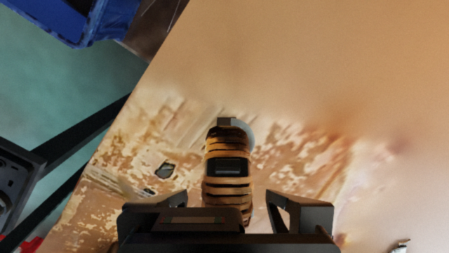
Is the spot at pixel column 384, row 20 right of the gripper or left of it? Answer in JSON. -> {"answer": "right"}
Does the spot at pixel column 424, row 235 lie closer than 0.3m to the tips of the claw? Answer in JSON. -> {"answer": false}
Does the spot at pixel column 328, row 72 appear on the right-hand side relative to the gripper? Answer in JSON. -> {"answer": true}
